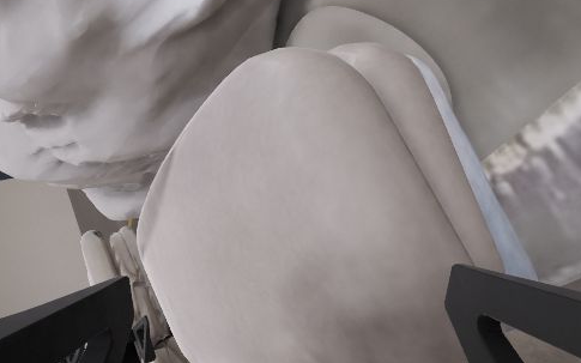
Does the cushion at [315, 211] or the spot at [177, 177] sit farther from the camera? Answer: The spot at [177, 177]
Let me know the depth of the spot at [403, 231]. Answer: 0.163 m
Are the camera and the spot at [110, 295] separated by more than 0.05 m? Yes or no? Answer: Yes
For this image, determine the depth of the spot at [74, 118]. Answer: 0.320 m
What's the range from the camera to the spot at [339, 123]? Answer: 0.169 m
